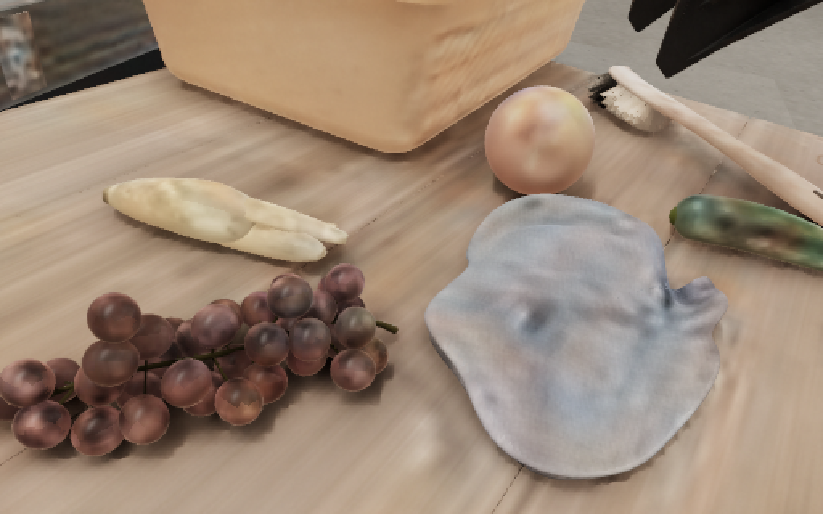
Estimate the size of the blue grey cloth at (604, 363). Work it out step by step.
Real size ≈ 14.6 cm
Edge pixels: (469, 243), (679, 430)
Size in the image = √((679 - 469)² + (430 - 243)²) = 281 px
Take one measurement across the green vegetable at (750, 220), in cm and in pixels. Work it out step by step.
Real size ≈ 2.9 cm
Edge pixels: (743, 250), (755, 202)
Size in the image = √((755 - 743)² + (250 - 202)²) = 49 px
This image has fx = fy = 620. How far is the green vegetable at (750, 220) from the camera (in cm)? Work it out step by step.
Distance from the camera = focal length · real size / size in the image = 620 · 2.9 / 49 = 36.7 cm
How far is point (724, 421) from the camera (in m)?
0.271
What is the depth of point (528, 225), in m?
0.348
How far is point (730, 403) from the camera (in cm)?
28.0
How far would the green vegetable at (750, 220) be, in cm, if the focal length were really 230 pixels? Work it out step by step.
Distance from the camera = focal length · real size / size in the image = 230 · 2.9 / 49 = 13.6 cm
